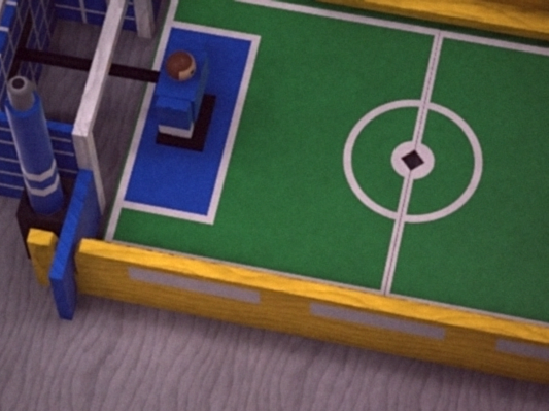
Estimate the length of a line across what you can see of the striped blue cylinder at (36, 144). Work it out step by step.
Physical size ≈ 1.3 cm
Edges: (16, 149), (50, 141)
Size in pixels = √((50 - 16)² + (149 - 141)²) = 35 px
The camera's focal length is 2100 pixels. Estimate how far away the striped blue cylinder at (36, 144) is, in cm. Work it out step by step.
Distance = focal length × physical size / size in pixels = 2100 × 1.3 / 35 = 78.0 cm
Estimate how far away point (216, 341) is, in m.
0.83
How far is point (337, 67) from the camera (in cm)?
87.7
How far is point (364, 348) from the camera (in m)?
0.83
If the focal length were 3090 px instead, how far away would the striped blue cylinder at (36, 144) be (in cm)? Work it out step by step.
Distance = focal length × physical size / size in pixels = 3090 × 1.3 / 35 = 114.8 cm
